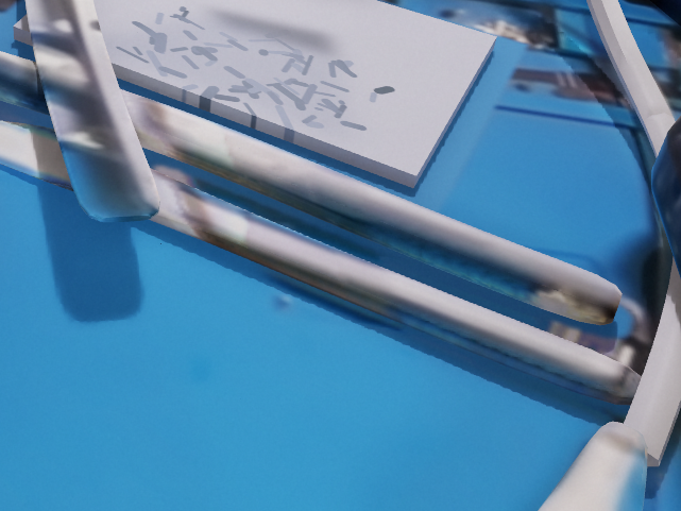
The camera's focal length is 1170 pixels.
What's the range from the camera to the silver metal spudger at [113, 180], in cm? A rough figure will do. Write numbers in words. -> Sixteen centimetres.
Using depth, how far is the silver metal pry bar at [471, 255] from the silver metal spudger at [113, 180], in cm? A rough figure will do. Write numbers in words. -> Five centimetres.
Roughly how far is the printed wipe sachet at [191, 41] from the white usb cable at [593, 496] in the actual scene, in cm? A rough figure will do. Write numbers in words. -> Ten centimetres.
From this vantage point, how far off is the printed wipe sachet at [191, 41], in cm? A rough figure will do. Write numbers in words. -> Twenty centimetres.
Estimate how far from the lens the silver metal pry bar at [471, 255] is. Answer in cm. A rough figure will do. Write numbers in words. -> Sixteen centimetres.
